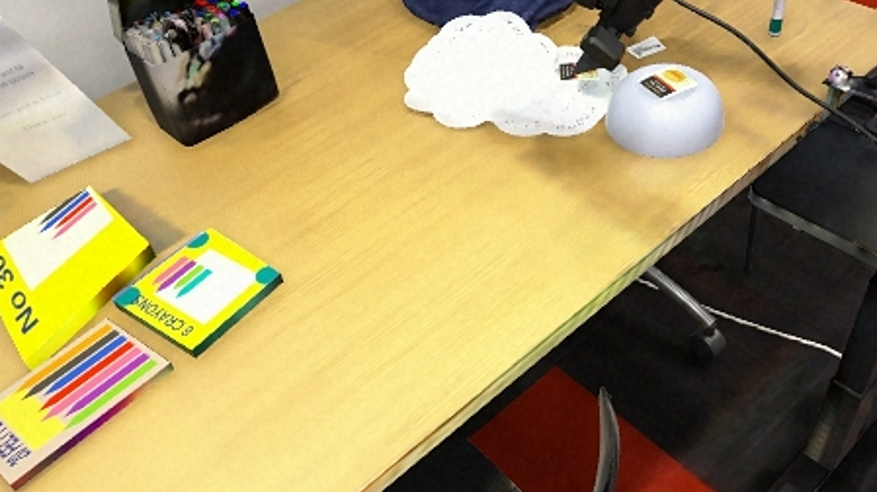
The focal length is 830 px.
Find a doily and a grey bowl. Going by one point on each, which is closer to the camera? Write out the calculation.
Doily: pixel (467, 90), depth ~ 132.9 cm
Grey bowl: pixel (690, 118), depth ~ 114.3 cm
Depths: 114.3 < 132.9
Answer: grey bowl
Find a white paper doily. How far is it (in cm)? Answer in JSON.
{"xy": [551, 112], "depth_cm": 126.9}
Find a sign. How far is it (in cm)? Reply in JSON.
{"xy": [57, 127], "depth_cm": 126.5}
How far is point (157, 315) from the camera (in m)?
1.030
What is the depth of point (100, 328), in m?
1.027
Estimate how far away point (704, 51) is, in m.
1.346
